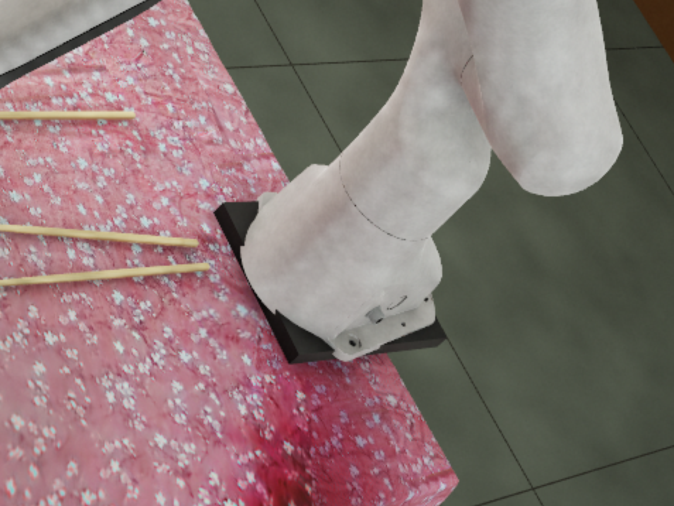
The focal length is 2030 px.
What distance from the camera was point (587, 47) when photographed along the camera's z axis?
1.629 m

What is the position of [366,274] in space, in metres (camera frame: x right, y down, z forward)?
(0.027, 0.020, 1.840)

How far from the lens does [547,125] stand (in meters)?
1.640

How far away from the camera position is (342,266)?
183.8 cm

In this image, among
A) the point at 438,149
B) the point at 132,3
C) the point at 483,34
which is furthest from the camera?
the point at 438,149

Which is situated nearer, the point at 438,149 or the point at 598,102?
the point at 598,102

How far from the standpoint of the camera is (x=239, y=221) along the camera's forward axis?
1.914 metres

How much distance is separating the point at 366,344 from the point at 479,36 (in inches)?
15.81

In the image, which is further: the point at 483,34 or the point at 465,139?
the point at 465,139

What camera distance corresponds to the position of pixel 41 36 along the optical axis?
1.427m

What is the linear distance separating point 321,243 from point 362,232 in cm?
4.4

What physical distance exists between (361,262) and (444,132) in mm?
150

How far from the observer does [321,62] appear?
3.371 m

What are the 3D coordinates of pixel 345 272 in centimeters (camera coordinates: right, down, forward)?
(0.8, 1.7, 184.0)

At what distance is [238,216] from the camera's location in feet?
6.288

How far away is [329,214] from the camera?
1823 mm

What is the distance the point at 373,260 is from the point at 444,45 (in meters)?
0.220
